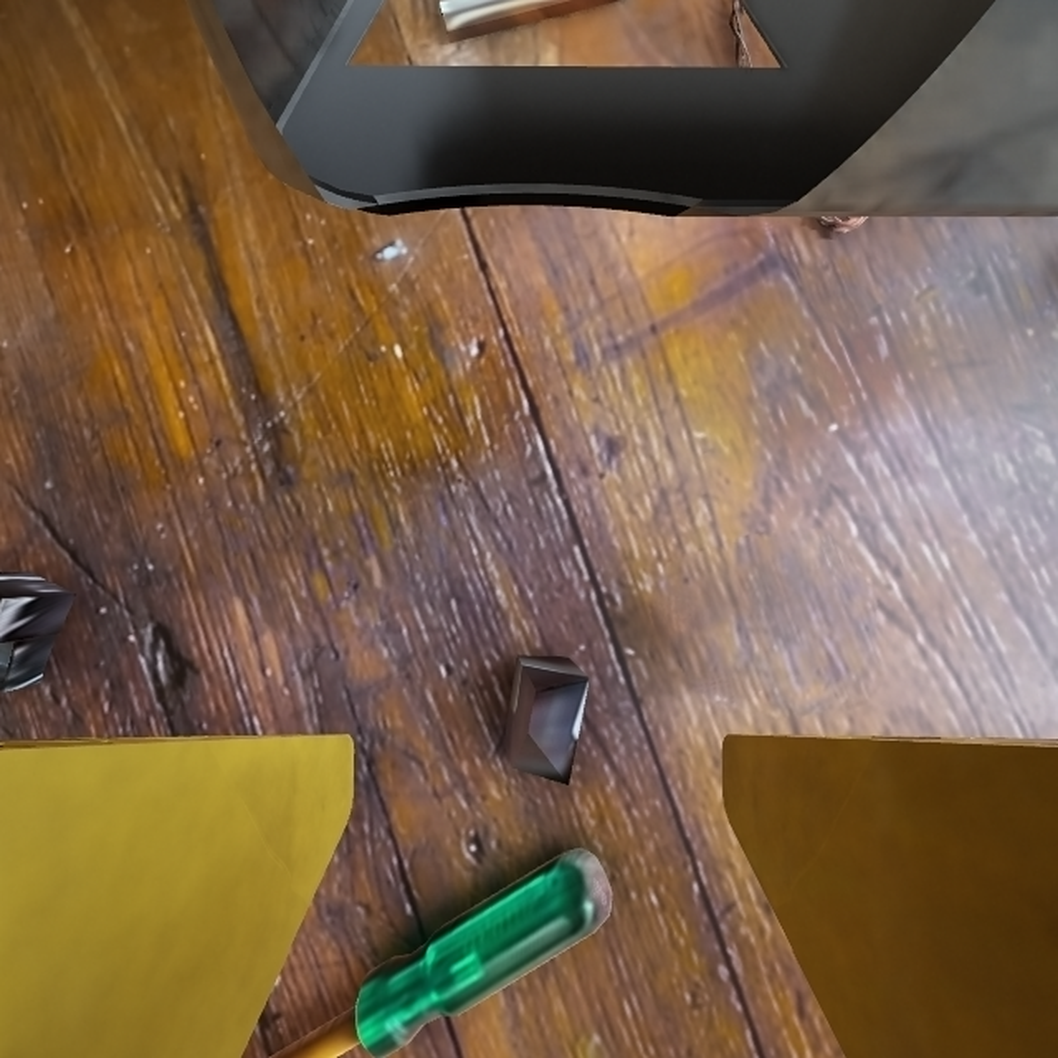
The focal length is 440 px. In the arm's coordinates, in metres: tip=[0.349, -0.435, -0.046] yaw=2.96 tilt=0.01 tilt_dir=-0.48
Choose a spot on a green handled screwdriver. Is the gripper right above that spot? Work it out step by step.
Green handled screwdriver: at (467, 972)
Going straight down, the gripper lands at: (536, 726)
Error right in the image: about -0.018 m
Error up in the image: about -0.065 m
Image right, in the arm's axes = (cos(yaw), sin(yaw)) = (cos(2.96), sin(2.96)) = (-0.984, 0.181)
Image up, in the arm's axes = (-sin(yaw), cos(yaw)) = (-0.181, -0.984)
Move = error right * image right + error up * image up = -0.018 * (-0.984, 0.181) + (-0.065) * (-0.181, -0.984) = (0.029, 0.061) m
Target = tip + move = (0.349, -0.435) + (0.029, 0.061) = (0.378, -0.374) m
Length of the move = sqrt(0.029^2 + 0.061^2) = 0.068 m
Lined up (within 0.02 m)? 0.068 >= 0.02, so no
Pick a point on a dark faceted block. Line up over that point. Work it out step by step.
Dark faceted block: at (543, 714)
Going straight down, the gripper lands at: (536, 726)
Error right in the image: about 0.002 m
Error up in the image: about 0.002 m
Image right, in the arm's axes = (cos(yaw), sin(yaw)) = (cos(2.96), sin(2.96)) = (-0.984, 0.181)
Image up, in the arm's axes = (-sin(yaw), cos(yaw)) = (-0.181, -0.984)
Move = error right * image right + error up * image up = 0.002 * (-0.984, 0.181) + 0.002 * (-0.181, -0.984) = (-0.002, -0.002) m
Target = tip + move = (0.349, -0.435) + (-0.002, -0.002) = (0.347, -0.437) m
Length of the move = sqrt((-0.002)^2 + (-0.002)^2) = 0.003 m
Lined up to begin with (within 0.02 m)? 0.003 < 0.02, so yes
